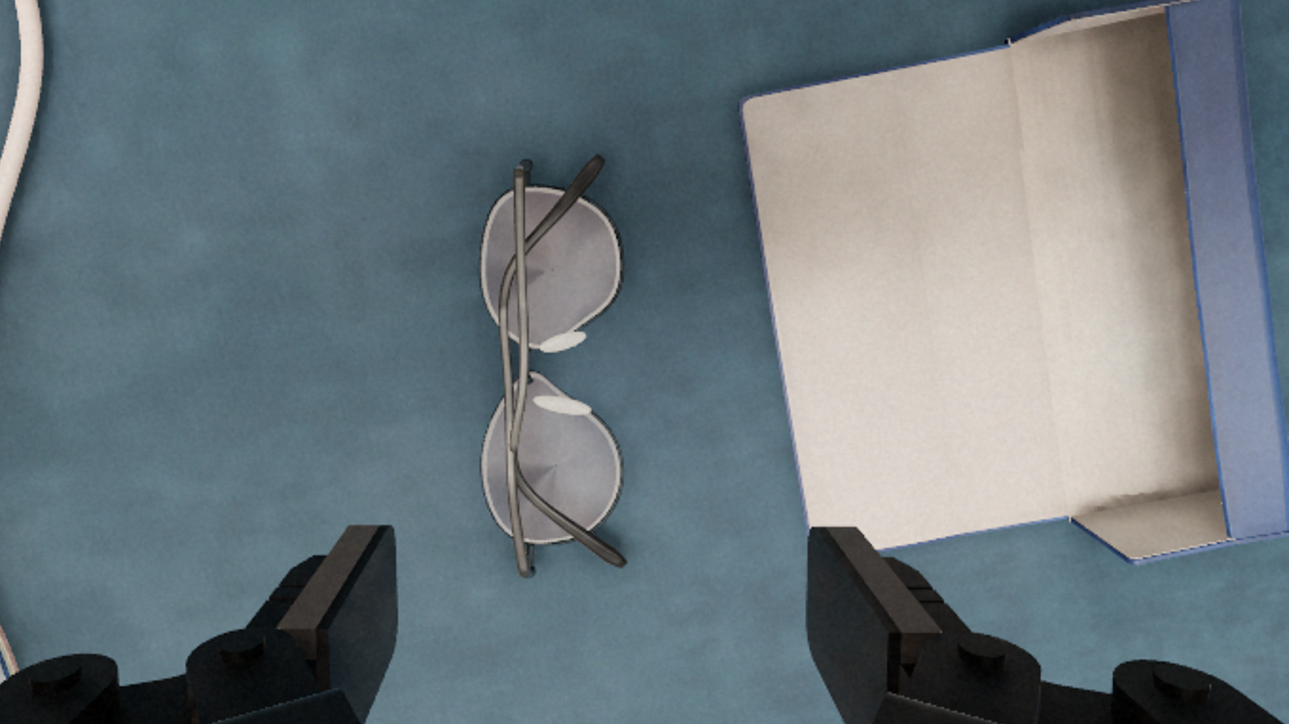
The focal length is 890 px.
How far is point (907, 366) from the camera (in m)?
0.289
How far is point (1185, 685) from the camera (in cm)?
9.1
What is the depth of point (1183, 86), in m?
0.248
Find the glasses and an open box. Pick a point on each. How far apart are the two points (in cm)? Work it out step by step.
Glasses: at (579, 253), depth ≈ 28.8 cm
Open box: at (1068, 311), depth ≈ 28.6 cm
Gap in the image plane ≈ 15.9 cm
Depth gap = 28.8 − 28.6 = 0.2 cm
Distance = √(gap in the image plane² + depth gap²) = √(15.9² + 0.2²) = 15.9 cm
